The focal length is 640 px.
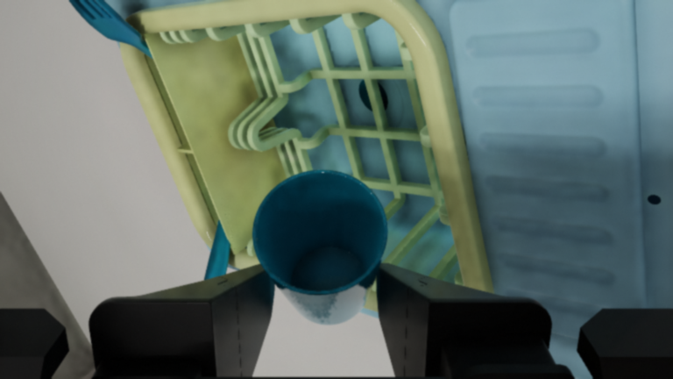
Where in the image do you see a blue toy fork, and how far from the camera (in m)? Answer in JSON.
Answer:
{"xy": [107, 19], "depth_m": 0.279}

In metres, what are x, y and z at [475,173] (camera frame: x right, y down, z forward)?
(0.046, -0.005, 0.212)

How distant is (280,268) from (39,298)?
35.86 inches

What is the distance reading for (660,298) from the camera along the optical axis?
194 millimetres

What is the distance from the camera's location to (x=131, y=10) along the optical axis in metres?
0.297

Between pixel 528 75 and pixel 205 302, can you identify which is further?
pixel 528 75

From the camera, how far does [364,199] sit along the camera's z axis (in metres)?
0.204

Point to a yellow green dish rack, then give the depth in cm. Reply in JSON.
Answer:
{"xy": [218, 46], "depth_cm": 31.3}

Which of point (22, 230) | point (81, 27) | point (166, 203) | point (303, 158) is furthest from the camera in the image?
point (22, 230)

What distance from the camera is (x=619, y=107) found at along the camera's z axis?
16.9cm

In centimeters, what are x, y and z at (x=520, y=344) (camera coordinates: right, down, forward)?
(4.2, 3.5, 14.7)

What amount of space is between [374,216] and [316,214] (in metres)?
0.028

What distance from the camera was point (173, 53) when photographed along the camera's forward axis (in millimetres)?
298

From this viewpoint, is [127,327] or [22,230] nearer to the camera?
[127,327]

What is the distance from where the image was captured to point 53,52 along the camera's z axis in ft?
1.950

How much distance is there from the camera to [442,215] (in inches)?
8.99

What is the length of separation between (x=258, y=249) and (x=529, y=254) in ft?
0.299

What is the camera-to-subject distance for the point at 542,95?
0.182m

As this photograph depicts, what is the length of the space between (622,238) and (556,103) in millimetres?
45
